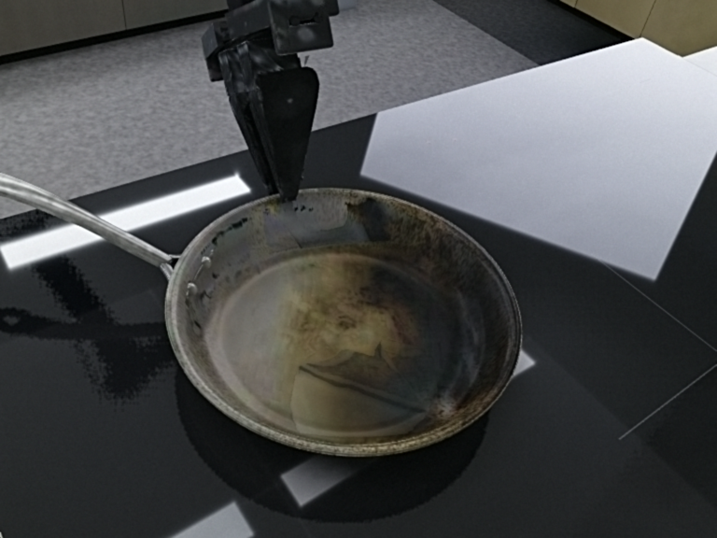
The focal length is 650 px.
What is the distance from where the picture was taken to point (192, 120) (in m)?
2.126

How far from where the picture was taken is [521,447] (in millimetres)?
364

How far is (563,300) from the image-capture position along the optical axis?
1.488 ft

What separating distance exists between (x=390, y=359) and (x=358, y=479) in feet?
0.266

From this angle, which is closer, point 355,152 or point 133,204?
point 133,204

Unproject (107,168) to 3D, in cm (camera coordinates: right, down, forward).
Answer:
(-72.9, -29.2, 189.7)

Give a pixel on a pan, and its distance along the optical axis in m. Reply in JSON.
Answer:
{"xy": [384, 331], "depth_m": 0.411}

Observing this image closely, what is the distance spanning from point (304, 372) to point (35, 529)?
155 millimetres

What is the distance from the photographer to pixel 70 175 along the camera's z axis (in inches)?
73.07

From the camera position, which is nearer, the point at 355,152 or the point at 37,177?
the point at 355,152

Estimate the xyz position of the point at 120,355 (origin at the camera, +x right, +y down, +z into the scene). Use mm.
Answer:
(-137, 50, 377)

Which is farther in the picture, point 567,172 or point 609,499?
point 567,172

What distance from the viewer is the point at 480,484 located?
34.5 centimetres

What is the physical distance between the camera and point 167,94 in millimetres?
2222

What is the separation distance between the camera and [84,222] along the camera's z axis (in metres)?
0.377

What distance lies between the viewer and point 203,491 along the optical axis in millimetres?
324

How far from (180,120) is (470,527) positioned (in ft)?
6.561

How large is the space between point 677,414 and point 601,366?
0.165ft
